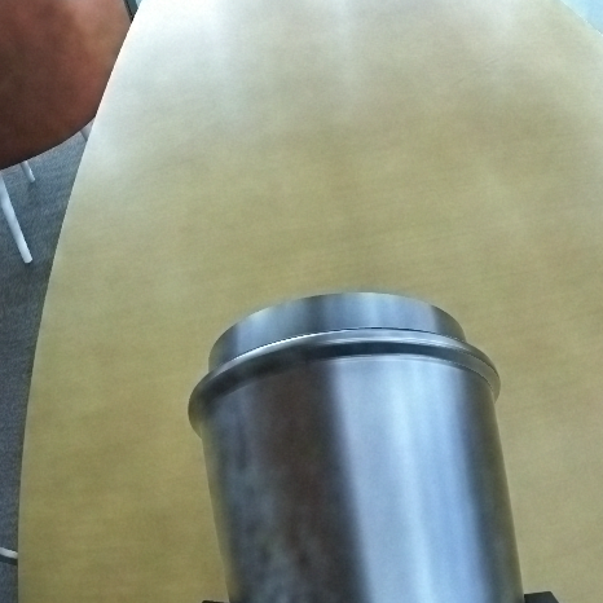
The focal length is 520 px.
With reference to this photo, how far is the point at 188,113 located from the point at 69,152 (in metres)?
1.60

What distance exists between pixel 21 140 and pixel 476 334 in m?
1.18

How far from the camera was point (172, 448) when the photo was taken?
0.709 feet

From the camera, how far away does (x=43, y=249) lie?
1424 millimetres

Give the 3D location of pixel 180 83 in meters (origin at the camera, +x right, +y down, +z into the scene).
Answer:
(-0.104, -0.181, 0.399)

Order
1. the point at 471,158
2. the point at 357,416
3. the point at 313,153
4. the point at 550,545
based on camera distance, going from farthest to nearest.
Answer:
1. the point at 313,153
2. the point at 471,158
3. the point at 550,545
4. the point at 357,416

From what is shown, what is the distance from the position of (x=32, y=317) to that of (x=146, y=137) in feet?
3.65

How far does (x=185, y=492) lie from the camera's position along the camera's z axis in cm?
20.4

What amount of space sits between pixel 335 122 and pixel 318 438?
0.28 meters

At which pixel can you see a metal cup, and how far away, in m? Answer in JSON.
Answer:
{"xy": [405, 549], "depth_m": 0.074}

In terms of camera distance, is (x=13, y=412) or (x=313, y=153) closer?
(x=313, y=153)

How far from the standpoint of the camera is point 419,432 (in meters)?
0.09

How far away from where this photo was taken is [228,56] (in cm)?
41.4

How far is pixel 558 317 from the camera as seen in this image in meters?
0.22

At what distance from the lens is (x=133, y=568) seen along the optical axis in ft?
0.61

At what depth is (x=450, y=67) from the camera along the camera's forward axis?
0.36 metres

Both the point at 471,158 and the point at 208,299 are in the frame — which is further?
the point at 471,158

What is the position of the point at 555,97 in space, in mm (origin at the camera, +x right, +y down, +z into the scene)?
(181, -149, 321)
